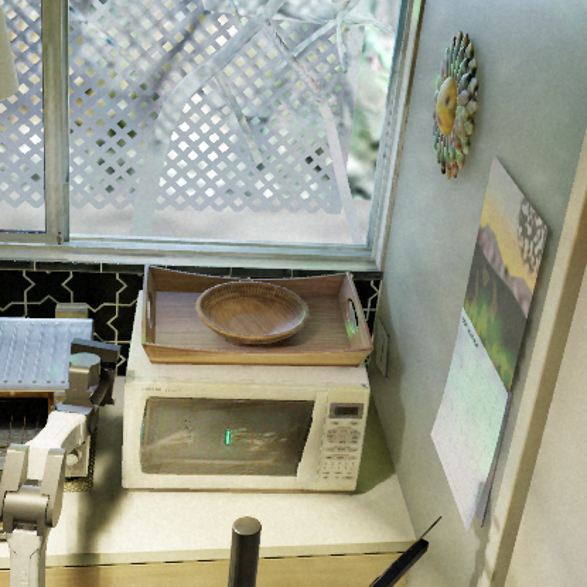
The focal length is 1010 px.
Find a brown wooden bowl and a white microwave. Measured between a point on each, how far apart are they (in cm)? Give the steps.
Brown wooden bowl: pixel (246, 310), depth: about 237.1 cm
White microwave: pixel (275, 446), depth: about 221.9 cm
Offset across the image: about 30.7 cm
Depth offset = 237.1 - 221.9 = 15.2 cm
Straight-line distance = sqrt(offset across the image^2 + depth offset^2) = sqrt(30.7^2 + 15.2^2) = 34.3 cm
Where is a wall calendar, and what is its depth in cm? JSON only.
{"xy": [481, 434], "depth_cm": 179.4}
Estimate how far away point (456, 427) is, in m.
1.931
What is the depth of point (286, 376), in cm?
218.6
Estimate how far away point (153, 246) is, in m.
2.572
